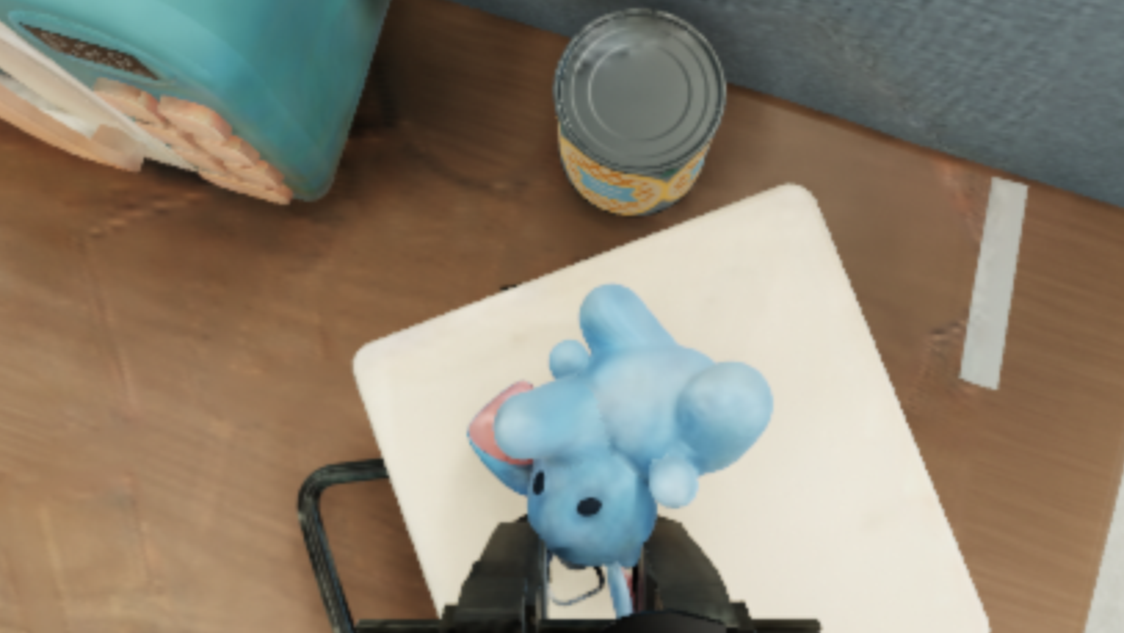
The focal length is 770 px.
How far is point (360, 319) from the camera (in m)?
0.329
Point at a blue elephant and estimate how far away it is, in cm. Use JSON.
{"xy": [689, 407], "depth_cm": 16.6}
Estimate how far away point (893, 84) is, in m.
0.308
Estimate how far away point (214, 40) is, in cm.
20.9
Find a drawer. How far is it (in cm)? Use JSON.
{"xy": [374, 468], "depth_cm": 28.1}
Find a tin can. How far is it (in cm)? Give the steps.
Location: (622, 106)
Edge pixels: (639, 8), (639, 214)
Apparent span = 214 - 8 = 206 px
Actual span ~ 7.8 cm
Depth = focal length * actual span / apparent span = 770 * 7.8 / 206 = 29.2 cm
